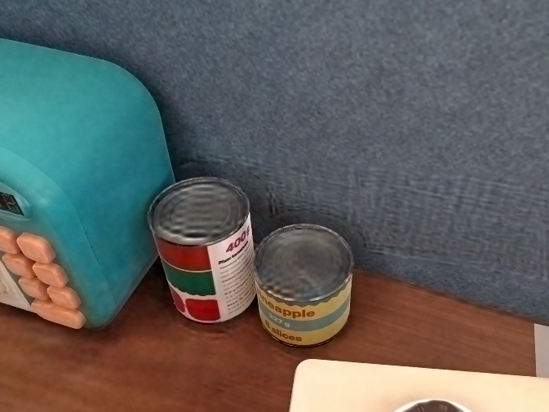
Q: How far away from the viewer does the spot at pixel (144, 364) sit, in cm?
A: ~33.9 cm
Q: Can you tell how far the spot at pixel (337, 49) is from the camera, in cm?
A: ~27.5 cm
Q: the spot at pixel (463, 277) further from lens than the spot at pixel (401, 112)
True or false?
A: True
